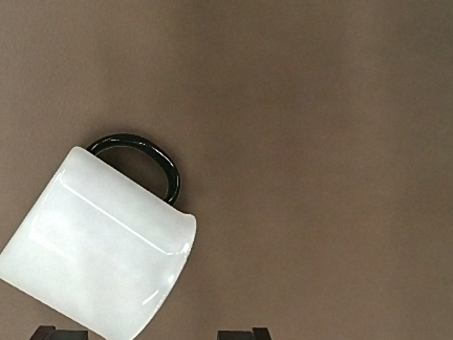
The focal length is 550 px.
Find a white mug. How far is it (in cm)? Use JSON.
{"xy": [87, 250], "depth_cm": 28.7}
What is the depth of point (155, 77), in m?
0.364
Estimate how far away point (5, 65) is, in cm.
34.7
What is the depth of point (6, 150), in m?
0.356
